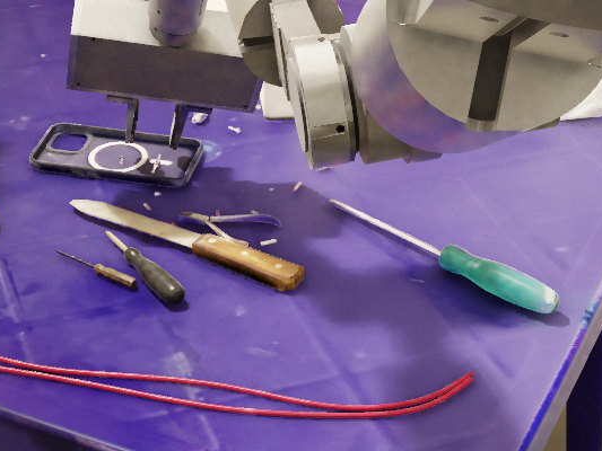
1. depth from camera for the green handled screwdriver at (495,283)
1.24 metres
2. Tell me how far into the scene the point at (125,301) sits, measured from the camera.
1.25 metres
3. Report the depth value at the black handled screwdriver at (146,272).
1.26 metres
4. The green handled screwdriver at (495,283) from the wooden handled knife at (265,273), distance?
0.19 metres
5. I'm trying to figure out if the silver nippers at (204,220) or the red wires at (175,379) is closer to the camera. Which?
The red wires
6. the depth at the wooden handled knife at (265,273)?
1.26 metres
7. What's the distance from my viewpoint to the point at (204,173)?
1.42 metres
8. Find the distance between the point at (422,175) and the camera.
1.41 metres
